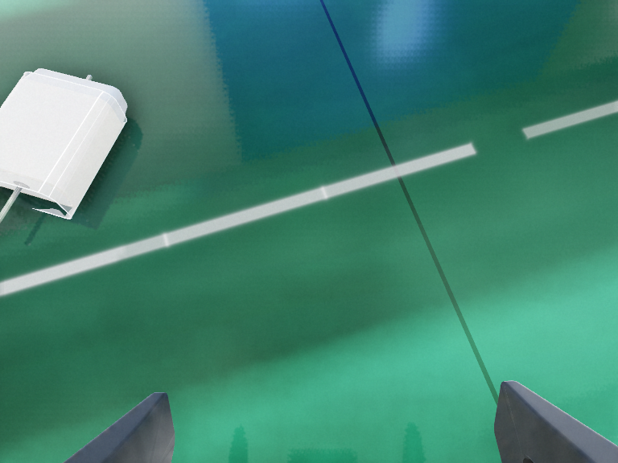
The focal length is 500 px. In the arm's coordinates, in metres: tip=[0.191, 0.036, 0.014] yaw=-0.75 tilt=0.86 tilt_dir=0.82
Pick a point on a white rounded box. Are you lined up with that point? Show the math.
White rounded box: pixel (36, 122)
Going straight down, the gripper lands at: (328, 426)
Offset right in the image ≈ -0.105 m
Offset up in the image ≈ 0.104 m
Image right, in the arm's axes = (cos(yaw), sin(yaw)) = (cos(-0.75), sin(-0.75)) = (0.732, -0.682)
Image up, in the arm's axes = (-sin(yaw), cos(yaw)) = (0.682, 0.732)
Move = offset right × image right + offset up × image up = -0.105 × (0.732, -0.682) + 0.104 × (0.682, 0.732) = (-0.006, 0.148) m
New position = tip + move = (0.191, 0.036) + (-0.006, 0.148) = (0.185, 0.184) m
Length of the move = √((-0.006)² + 0.148²) = 0.148 m
Lined up (within 0.02 m)? 0.148 ≥ 0.02, so no
